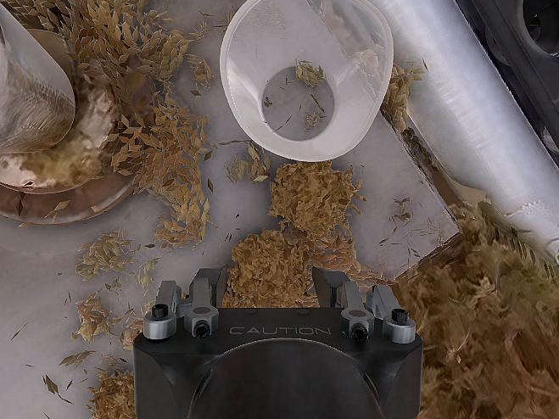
<question>Which is further off, the spot at pixel [225, 255] or the spot at pixel [1, 33]?</question>
<answer>The spot at pixel [225, 255] is further away.</answer>
<question>Along the camera's depth axis, how much farther is the spot at pixel [371, 166] than the clear plastic cup @ [346, 28]?</question>
<answer>Roughly 5.8 cm.</answer>
<question>Range to the spot at pixel [43, 148]?</question>
<answer>The depth is 19.9 cm.</answer>
<question>Camera distance of the spot at pixel [269, 270]?</question>
<answer>The depth is 21.9 cm.</answer>
<question>What distance is the spot at pixel [500, 65] from the camera at?</question>
<answer>31.4 cm.</answer>
